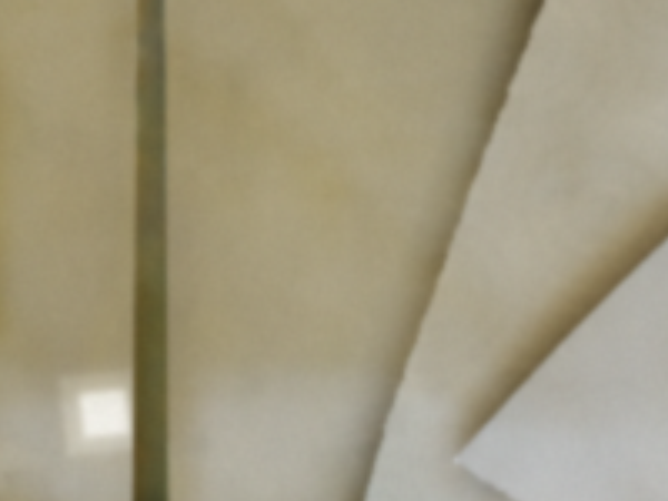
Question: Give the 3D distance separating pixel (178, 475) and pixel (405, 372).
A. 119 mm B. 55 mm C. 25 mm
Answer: B

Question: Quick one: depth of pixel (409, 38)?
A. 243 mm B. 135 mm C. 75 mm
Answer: A

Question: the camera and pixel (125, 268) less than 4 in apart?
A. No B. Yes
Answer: A

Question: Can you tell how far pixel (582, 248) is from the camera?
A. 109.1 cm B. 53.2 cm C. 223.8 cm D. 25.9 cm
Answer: D

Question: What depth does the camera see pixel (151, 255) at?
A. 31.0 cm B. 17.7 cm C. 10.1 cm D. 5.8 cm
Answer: B

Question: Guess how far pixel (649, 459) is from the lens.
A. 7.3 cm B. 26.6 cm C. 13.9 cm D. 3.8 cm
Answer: B

